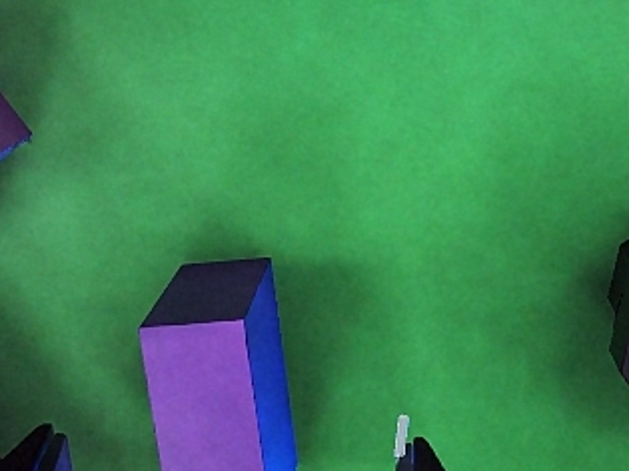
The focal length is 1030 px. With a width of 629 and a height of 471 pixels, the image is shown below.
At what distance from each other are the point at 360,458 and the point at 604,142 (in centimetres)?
6.7

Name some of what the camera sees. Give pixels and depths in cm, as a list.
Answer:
- purple rectangular block (224,378): 14.5 cm

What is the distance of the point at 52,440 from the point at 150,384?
1.50 inches

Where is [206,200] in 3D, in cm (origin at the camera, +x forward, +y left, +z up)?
(16.6, 1.7, 0.6)

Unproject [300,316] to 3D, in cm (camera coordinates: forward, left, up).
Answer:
(17.0, 0.2, -1.3)

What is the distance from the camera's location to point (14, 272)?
0.17 m

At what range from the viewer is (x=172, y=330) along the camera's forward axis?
0.471 ft

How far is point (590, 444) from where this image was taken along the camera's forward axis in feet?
0.56

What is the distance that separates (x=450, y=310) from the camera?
0.17m

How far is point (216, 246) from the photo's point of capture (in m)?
0.17

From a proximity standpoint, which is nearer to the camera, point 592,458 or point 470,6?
point 470,6

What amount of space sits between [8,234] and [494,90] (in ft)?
0.27

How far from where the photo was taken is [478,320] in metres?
0.17

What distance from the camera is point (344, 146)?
0.16 meters

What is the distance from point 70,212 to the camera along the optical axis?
0.17 meters

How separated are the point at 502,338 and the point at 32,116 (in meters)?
0.08
